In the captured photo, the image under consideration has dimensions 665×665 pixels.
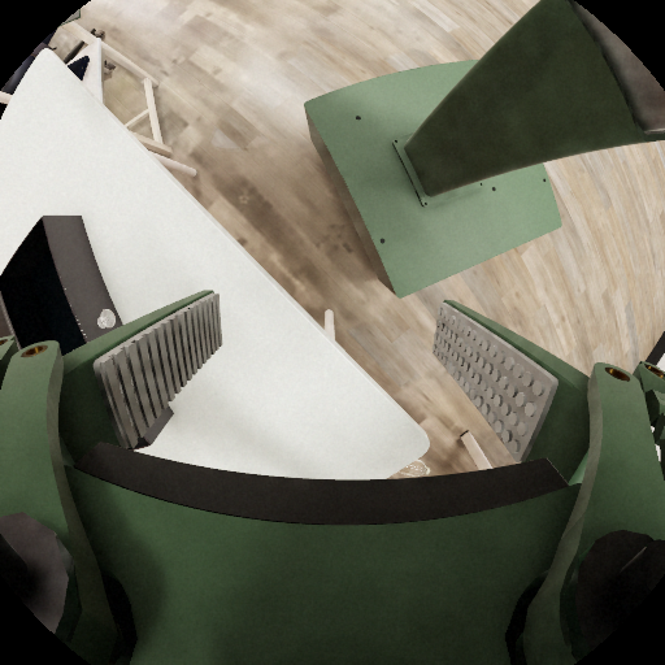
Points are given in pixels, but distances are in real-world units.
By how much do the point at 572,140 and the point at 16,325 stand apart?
59.4cm

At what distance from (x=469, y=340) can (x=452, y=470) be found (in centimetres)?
154.4

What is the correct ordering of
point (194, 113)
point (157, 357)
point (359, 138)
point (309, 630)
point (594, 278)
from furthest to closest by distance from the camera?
point (594, 278), point (194, 113), point (359, 138), point (157, 357), point (309, 630)

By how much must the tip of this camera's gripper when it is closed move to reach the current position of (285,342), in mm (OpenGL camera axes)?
(-39, -17, -119)

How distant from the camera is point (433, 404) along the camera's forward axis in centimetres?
115.0

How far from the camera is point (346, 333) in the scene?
3.414ft

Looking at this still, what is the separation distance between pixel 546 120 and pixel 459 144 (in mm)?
195

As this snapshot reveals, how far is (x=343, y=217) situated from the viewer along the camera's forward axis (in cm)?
90.6

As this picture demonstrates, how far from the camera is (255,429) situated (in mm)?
272

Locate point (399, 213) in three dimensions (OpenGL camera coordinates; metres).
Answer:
(0.155, 0.275, -0.604)

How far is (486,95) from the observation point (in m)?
0.213

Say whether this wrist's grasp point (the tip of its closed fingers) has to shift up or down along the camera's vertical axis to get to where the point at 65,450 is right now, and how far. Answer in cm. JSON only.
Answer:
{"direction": "down", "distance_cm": 2.9}

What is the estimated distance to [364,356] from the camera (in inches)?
42.19

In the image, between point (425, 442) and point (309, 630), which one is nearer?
point (309, 630)

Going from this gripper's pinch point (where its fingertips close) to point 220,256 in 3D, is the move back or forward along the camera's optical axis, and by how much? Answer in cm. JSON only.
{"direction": "forward", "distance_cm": 9.4}

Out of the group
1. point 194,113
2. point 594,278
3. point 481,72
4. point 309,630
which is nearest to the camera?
point 309,630

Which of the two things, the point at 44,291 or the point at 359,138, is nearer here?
the point at 44,291

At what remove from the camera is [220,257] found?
216mm

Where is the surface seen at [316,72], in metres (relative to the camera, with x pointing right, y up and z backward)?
(-0.059, 0.941, -0.716)

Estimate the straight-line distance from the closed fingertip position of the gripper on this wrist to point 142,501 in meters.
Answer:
0.108

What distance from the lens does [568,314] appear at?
3.339 ft

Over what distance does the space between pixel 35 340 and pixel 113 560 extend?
1.240 feet

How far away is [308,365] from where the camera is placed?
248 mm

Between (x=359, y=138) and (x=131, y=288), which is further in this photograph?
(x=359, y=138)

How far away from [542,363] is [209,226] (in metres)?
0.235

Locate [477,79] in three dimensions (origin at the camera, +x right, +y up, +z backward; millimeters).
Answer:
(170, 297, -206)

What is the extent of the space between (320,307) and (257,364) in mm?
770
